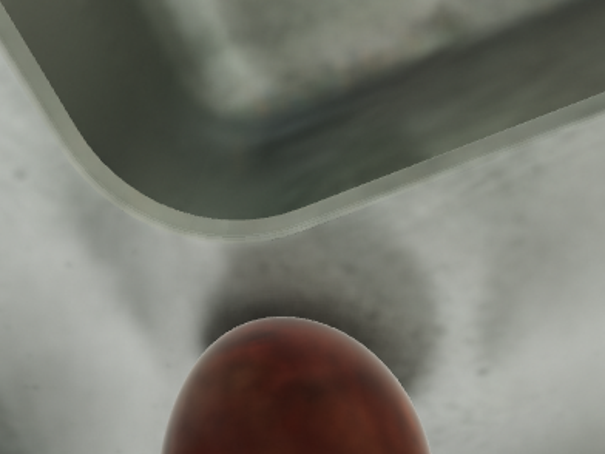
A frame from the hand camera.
- I need the actual distance from the spot at pixel (x=426, y=54) to the spot at pixel (x=581, y=8), not the on-screen one.
- Straight line: 64 millimetres.
- I need the actual distance from the spot at pixel (x=247, y=264) to the spot at pixel (x=175, y=408), not the on-screen one.
- Straight line: 38 millimetres.
- I need the actual distance from the spot at pixel (x=439, y=368) to the spot at pixel (x=107, y=179), not the on-screen one.
- Straight line: 107 millimetres.
